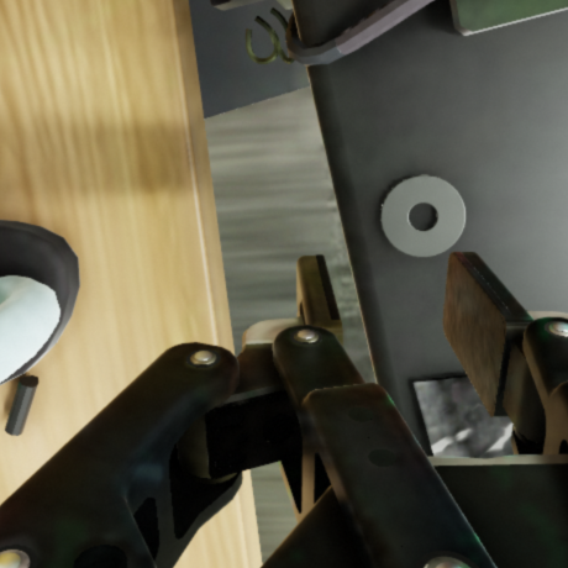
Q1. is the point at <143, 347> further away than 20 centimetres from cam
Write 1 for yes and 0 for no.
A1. 1

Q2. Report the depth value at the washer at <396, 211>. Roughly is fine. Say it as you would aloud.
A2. twenty-one centimetres

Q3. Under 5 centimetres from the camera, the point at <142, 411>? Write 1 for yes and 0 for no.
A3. 0

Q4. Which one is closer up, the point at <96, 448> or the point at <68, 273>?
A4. the point at <96, 448>

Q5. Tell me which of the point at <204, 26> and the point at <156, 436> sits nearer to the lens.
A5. the point at <156, 436>

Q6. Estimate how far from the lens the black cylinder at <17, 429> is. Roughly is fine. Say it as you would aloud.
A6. thirty-three centimetres

